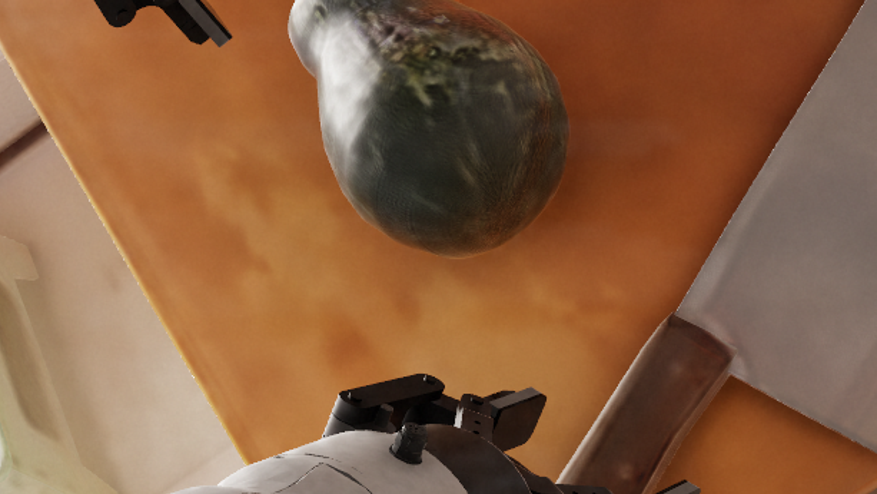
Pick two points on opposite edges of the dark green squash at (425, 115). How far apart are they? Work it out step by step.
True size ≈ 9.5 cm
Edge pixels: (324, 147), (554, 75)
Apparent size = √((554 − 324)² + (147 − 75)²) = 241 px
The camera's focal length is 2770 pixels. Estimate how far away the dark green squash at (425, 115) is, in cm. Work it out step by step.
Depth = focal length × true size / apparent size = 2770 × 9.5 / 241 = 109.2 cm
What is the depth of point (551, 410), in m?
1.121
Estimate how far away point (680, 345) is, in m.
1.089
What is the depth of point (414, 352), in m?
1.142
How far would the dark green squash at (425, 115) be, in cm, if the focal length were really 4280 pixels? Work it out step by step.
Depth = focal length × true size / apparent size = 4280 × 9.5 / 241 = 168.7 cm
